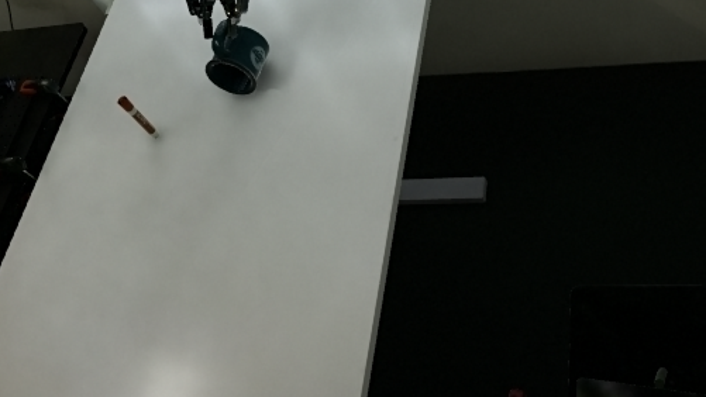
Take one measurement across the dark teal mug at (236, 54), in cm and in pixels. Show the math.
True size ≈ 13.4 cm
Edges: (225, 91), (246, 26)
Size in the image = √((246 − 225)² + (91 − 26)²) = 68 px
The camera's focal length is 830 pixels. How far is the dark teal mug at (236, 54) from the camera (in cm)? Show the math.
Depth = focal length × true size ÷ size in the image = 830 × 13.4 ÷ 68 = 163.6 cm
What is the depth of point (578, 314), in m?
1.22
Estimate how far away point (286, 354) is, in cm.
129.2
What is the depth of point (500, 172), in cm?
230.4
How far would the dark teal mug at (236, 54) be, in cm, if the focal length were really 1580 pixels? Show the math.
Depth = focal length × true size ÷ size in the image = 1580 × 13.4 ÷ 68 = 311.4 cm
